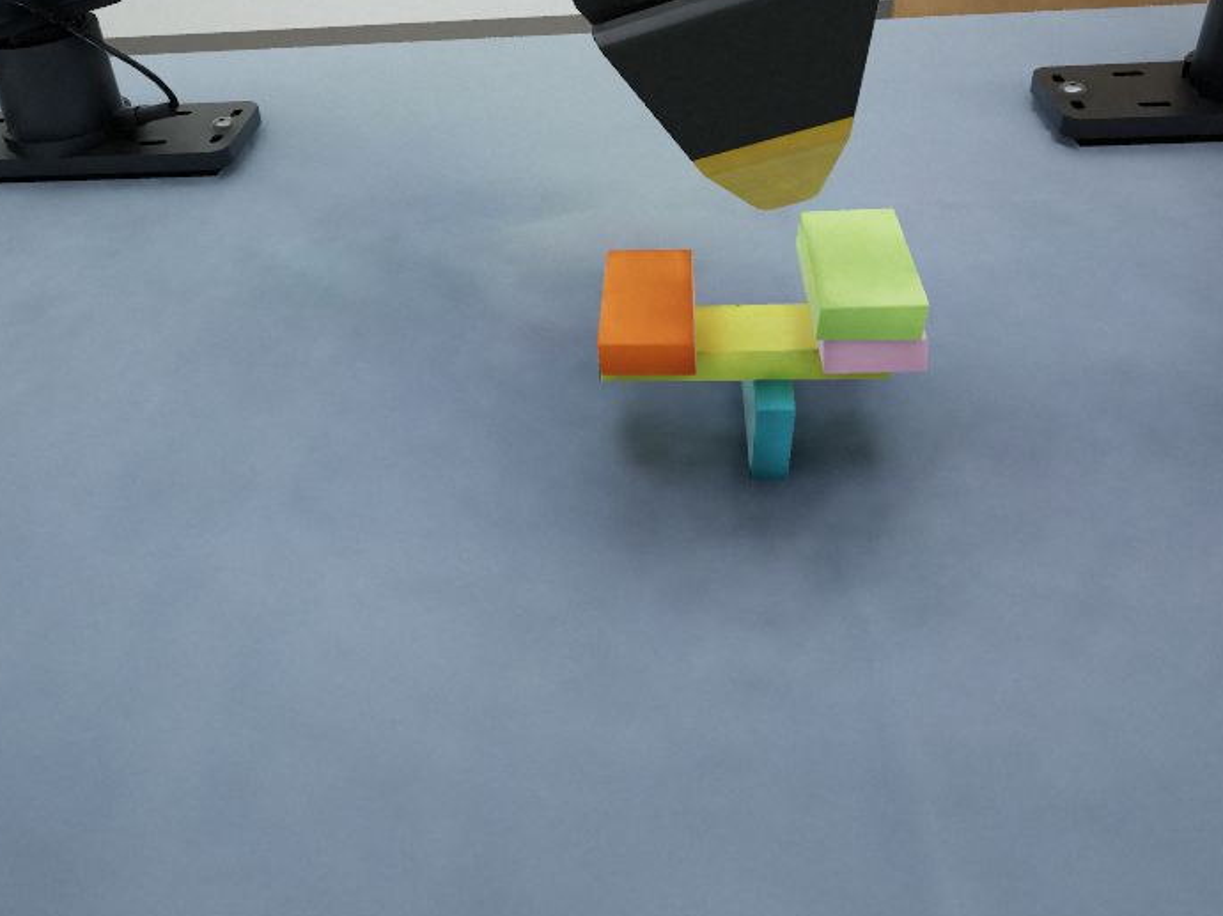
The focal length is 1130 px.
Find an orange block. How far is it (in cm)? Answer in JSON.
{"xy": [635, 282], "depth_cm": 37.5}
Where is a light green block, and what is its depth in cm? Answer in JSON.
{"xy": [844, 256], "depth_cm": 35.2}
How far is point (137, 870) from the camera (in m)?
0.274
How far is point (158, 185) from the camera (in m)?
0.600
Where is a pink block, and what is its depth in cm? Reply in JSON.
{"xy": [853, 351], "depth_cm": 33.8}
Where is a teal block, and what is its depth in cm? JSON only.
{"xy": [773, 434], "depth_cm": 35.8}
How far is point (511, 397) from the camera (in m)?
0.419
